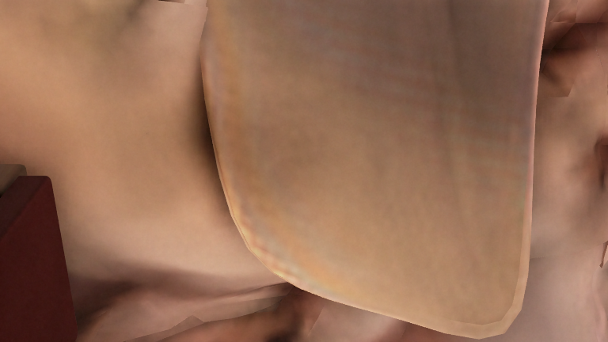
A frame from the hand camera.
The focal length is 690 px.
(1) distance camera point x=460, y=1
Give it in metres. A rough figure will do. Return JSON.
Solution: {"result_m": 0.08}
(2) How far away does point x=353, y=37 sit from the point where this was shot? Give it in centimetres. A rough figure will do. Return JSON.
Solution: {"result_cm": 8}
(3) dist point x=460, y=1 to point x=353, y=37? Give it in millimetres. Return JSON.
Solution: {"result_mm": 14}
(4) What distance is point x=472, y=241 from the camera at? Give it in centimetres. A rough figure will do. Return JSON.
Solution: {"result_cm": 9}
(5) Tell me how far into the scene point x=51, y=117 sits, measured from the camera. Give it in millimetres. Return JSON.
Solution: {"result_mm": 84}
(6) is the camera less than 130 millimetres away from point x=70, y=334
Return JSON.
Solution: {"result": true}
